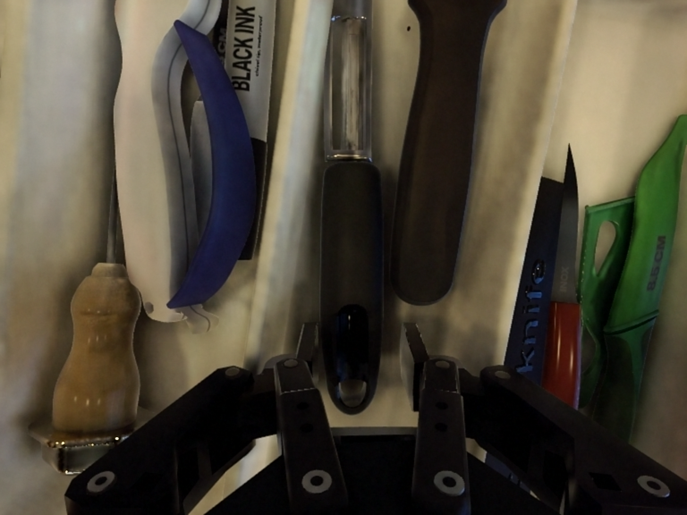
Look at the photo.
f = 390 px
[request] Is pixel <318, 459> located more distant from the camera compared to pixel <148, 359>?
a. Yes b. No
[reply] b
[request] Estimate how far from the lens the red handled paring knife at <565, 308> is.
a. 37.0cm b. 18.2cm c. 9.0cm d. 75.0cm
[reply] b
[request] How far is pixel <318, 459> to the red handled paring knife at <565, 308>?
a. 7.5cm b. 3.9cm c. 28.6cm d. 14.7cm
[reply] d
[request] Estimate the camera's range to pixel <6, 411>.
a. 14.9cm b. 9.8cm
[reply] a
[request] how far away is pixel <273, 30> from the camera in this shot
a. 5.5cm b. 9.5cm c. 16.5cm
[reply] c
